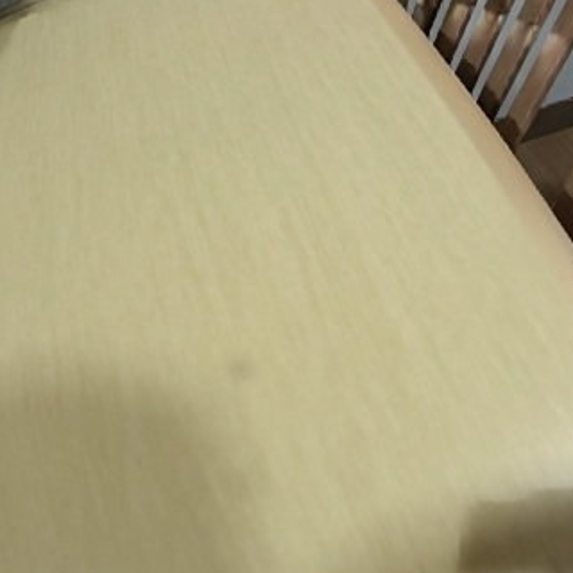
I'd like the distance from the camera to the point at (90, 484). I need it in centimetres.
roughly 26.4 centimetres
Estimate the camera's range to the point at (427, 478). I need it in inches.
roughly 9.6 inches
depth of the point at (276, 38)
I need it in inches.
roughly 15.8 inches
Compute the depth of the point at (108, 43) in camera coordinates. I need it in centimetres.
roughly 43.0 centimetres
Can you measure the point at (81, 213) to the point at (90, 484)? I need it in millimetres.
roughly 163 millimetres
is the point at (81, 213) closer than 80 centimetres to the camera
yes
